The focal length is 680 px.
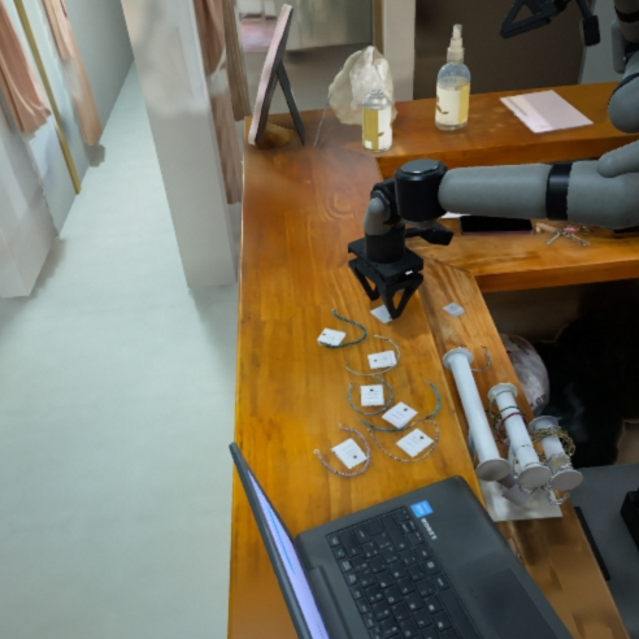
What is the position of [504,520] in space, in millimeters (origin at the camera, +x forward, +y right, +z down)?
(979, 268, 290)

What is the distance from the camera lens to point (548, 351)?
2078mm

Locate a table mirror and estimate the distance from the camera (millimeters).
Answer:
(261,116), 1449 millimeters

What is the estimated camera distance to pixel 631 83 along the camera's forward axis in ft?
3.65

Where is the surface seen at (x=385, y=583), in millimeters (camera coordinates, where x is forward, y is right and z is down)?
(687, 67, 268)

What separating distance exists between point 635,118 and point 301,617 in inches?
38.66

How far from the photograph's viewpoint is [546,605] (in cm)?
65.9

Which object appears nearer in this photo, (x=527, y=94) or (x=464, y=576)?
(x=464, y=576)

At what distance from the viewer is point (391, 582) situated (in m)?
0.69

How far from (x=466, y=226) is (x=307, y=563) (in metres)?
1.05

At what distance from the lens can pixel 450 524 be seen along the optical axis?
28.99 inches

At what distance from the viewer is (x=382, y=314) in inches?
41.08

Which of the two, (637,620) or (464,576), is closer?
(464,576)

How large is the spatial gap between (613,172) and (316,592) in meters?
0.52

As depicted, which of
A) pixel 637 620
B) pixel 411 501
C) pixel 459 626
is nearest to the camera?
pixel 459 626

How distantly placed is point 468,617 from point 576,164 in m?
0.48

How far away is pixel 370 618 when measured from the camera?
2.163ft

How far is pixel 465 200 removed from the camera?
2.547 feet

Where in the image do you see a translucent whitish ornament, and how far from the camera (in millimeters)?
(346, 88), 1500 millimeters
